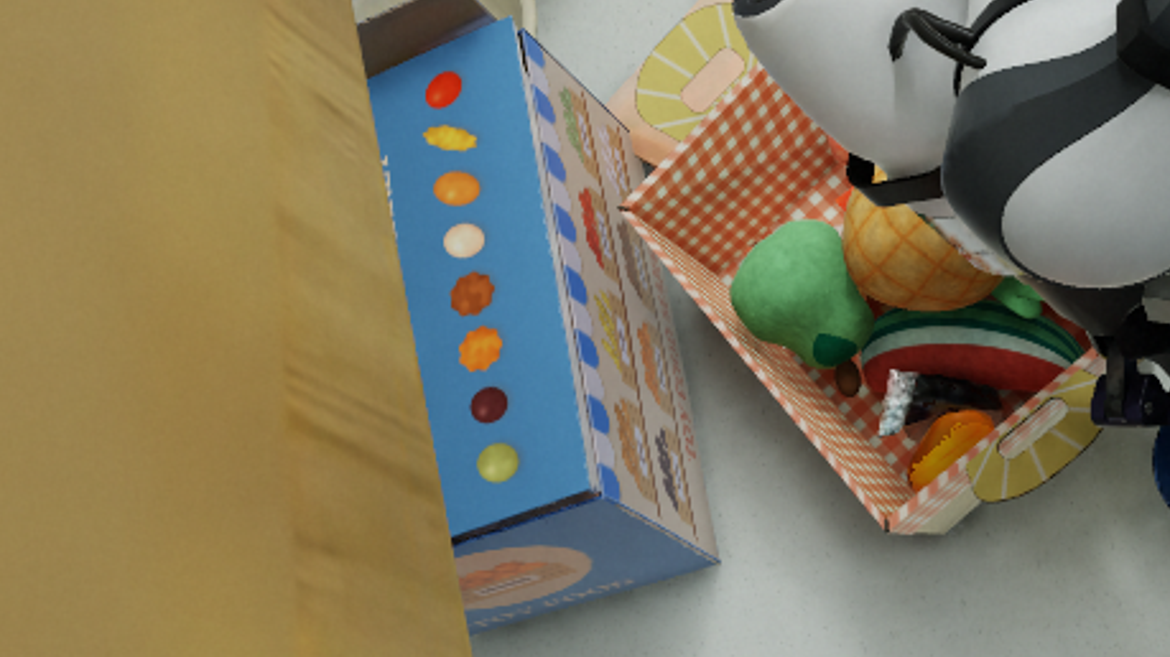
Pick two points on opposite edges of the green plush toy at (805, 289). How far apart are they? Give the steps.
True span ~ 7.8 cm
Edge pixels: (749, 252), (871, 333)
Span in pixels = sqrt((871 - 749)**2 + (333 - 252)**2) = 146 px
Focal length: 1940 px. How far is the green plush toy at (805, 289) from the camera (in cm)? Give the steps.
Depth = focal length * true span / span in pixels = 1940 * 7.8 / 146 = 103.6 cm
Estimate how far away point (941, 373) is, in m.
1.032
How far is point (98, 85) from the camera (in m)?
0.513
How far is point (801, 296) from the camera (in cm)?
102.2
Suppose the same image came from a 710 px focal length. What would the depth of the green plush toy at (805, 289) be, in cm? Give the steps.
Depth = focal length * true span / span in pixels = 710 * 7.8 / 146 = 37.9 cm
